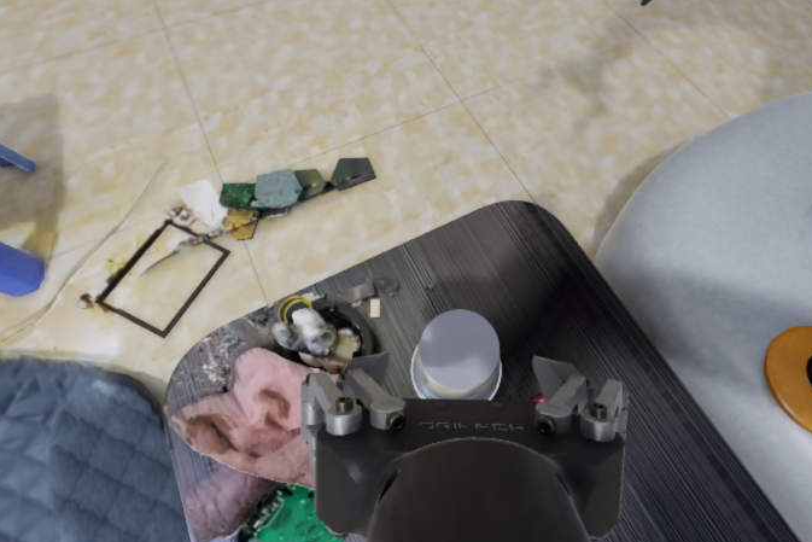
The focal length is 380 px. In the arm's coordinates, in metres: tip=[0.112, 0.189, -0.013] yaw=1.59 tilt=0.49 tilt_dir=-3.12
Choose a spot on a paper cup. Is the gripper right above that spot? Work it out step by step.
Paper cup: pixel (463, 344)
Where the gripper would land: (459, 361)
Error right in the image: about 0.002 m
Error up in the image: about 0.012 m
Image right, in the arm's axes = (cos(yaw), sin(yaw)) = (cos(1.59), sin(1.59)) = (-0.019, 1.000)
Image up, in the arm's axes = (-sin(yaw), cos(yaw)) = (-1.000, -0.019)
Move = error right * image right + error up * image up = 0.002 * (-0.019, 1.000) + 0.012 * (-1.000, -0.019) = (-0.012, 0.002) m
Goal = tip + move = (0.112, 0.189) + (-0.012, 0.002) = (0.100, 0.191) m
Length of the move = sqrt((-0.012)^2 + 0.002^2) = 0.012 m
Lined up (within 0.02 m)? 0.012 < 0.02, so yes
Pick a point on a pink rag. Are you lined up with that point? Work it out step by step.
Pink rag: pixel (258, 425)
Where the gripper would land: (459, 361)
Error right in the image: about -0.142 m
Error up in the image: about -0.041 m
Image right, in the arm's axes = (cos(yaw), sin(yaw)) = (cos(1.59), sin(1.59)) = (-0.019, 1.000)
Image up, in the arm's axes = (-sin(yaw), cos(yaw)) = (-1.000, -0.019)
Move = error right * image right + error up * image up = -0.142 * (-0.019, 1.000) + (-0.041) * (-1.000, -0.019) = (0.044, -0.141) m
Goal = tip + move = (0.112, 0.189) + (0.044, -0.141) = (0.156, 0.048) m
Length of the move = sqrt(0.044^2 + (-0.141)^2) = 0.148 m
Lined up (within 0.02 m)? 0.148 >= 0.02, so no
